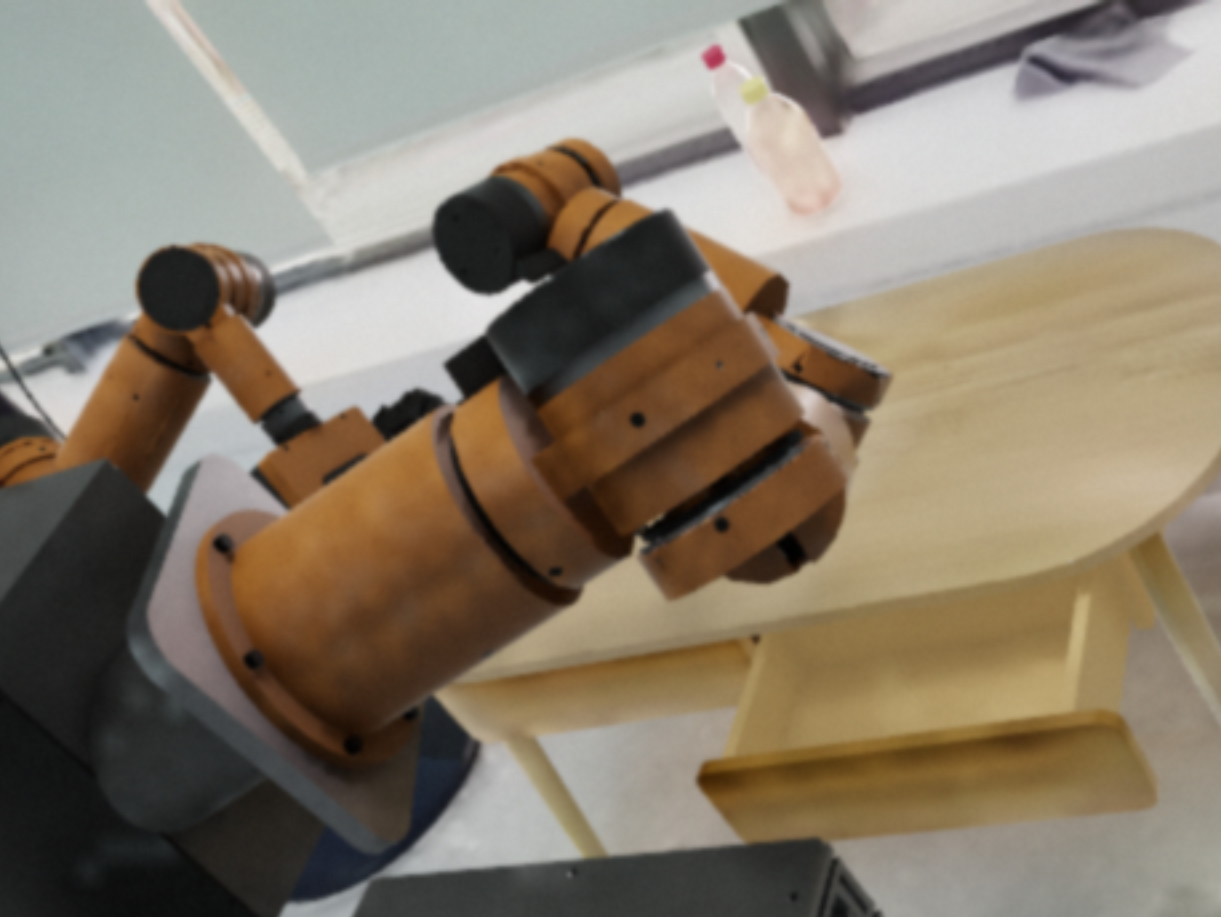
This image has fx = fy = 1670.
depth reading for the grey cloth at (1153, 38) ... 7ft
